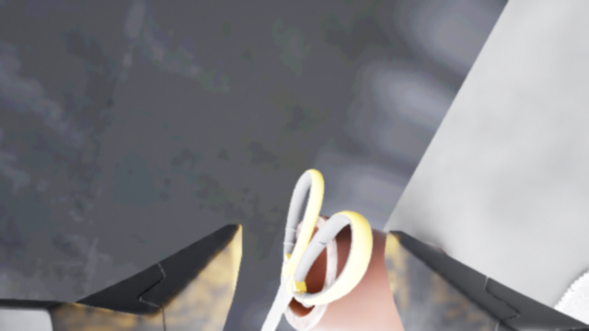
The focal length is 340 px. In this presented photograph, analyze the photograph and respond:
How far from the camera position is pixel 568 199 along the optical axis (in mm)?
210

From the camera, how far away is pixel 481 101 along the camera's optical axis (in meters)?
0.290

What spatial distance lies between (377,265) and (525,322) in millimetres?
178

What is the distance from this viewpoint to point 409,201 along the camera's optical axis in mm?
335

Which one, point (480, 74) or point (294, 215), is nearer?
point (294, 215)

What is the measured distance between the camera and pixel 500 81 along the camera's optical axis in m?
0.279

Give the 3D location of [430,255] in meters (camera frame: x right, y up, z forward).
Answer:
(0.034, -0.022, 0.085)

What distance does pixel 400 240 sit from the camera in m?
0.096

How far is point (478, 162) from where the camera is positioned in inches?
10.87

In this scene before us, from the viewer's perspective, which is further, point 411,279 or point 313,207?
point 313,207

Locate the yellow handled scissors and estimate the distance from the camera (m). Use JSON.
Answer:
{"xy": [292, 284], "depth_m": 0.238}

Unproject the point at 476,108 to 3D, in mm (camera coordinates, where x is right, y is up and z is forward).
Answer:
(155, 48, 293)

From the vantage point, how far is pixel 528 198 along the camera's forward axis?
0.760 ft

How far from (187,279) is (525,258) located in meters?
0.235

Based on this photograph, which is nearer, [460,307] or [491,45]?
[460,307]

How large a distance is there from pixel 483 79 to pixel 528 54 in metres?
0.038

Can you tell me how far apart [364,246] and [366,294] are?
59 millimetres

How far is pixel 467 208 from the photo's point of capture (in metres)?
0.273
